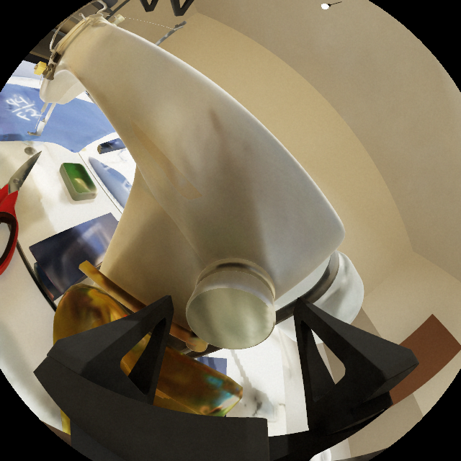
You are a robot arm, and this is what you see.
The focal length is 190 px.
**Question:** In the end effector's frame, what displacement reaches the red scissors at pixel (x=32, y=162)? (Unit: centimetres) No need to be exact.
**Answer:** left 28 cm, up 12 cm and forward 7 cm

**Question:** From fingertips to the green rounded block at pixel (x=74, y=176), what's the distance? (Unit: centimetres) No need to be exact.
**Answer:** around 28 cm

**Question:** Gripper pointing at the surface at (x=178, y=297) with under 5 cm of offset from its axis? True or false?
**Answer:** true

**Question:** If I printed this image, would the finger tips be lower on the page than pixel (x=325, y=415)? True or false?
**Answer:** false

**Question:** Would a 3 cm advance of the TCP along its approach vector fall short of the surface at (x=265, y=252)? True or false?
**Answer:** false

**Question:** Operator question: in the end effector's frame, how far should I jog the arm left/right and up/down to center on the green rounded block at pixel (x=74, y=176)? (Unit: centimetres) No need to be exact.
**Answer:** left 23 cm and up 9 cm

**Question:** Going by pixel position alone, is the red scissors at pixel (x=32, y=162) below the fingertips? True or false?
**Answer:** false

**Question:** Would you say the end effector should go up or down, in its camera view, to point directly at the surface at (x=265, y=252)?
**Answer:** up

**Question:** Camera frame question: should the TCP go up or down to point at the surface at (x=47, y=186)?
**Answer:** up

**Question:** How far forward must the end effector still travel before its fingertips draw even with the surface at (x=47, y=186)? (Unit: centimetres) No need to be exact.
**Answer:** around 7 cm

